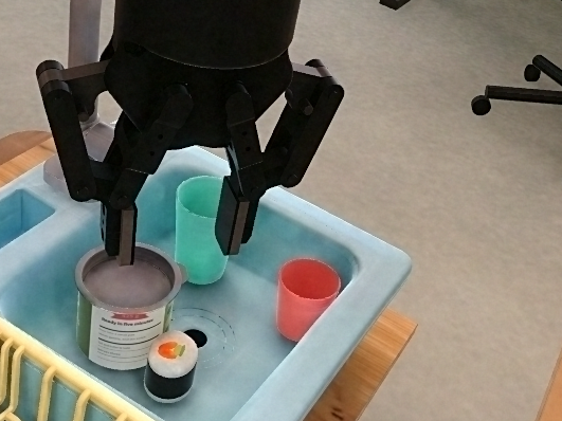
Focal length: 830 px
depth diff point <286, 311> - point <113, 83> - 23.1 centimetres
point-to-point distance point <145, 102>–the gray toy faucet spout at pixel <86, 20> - 19.7 centimetres
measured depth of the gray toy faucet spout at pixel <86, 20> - 52.3 centimetres
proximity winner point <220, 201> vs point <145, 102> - Point <145, 102>
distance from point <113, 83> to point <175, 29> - 4.4 centimetres
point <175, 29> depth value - 31.3 centimetres
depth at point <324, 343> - 51.8 centimetres
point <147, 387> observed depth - 52.2 centimetres
